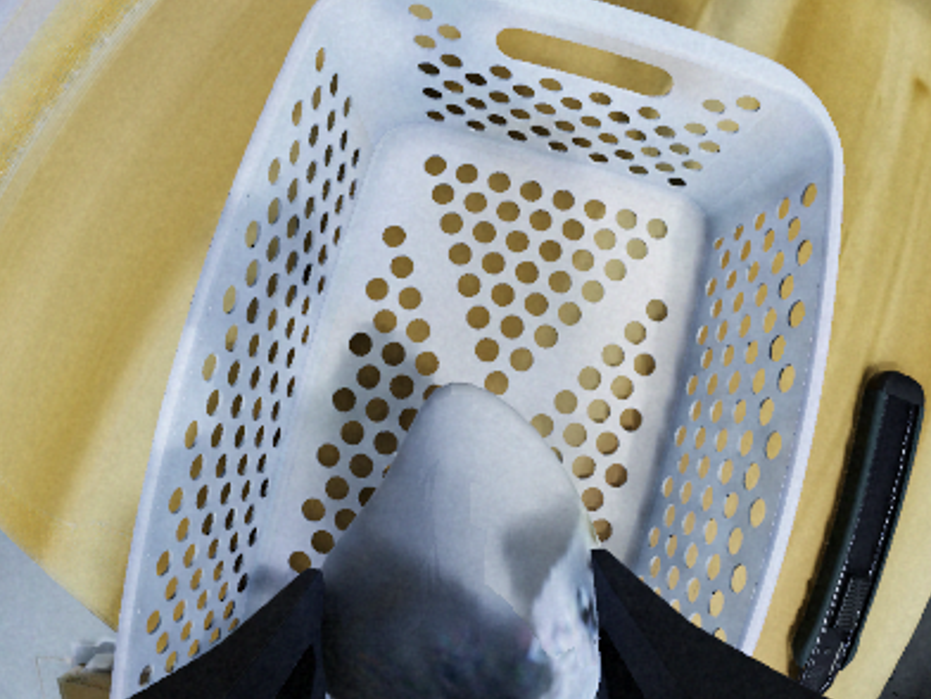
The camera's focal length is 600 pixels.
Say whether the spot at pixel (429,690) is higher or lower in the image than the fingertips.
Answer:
Lower
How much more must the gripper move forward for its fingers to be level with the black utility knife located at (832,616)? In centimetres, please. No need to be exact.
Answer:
7 cm
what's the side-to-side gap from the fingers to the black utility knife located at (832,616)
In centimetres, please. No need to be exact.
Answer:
Right 17 cm
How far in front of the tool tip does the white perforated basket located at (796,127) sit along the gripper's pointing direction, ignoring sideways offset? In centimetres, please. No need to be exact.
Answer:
11 cm
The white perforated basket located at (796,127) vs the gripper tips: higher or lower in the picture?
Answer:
Higher
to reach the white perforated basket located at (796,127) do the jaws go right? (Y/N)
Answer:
Y
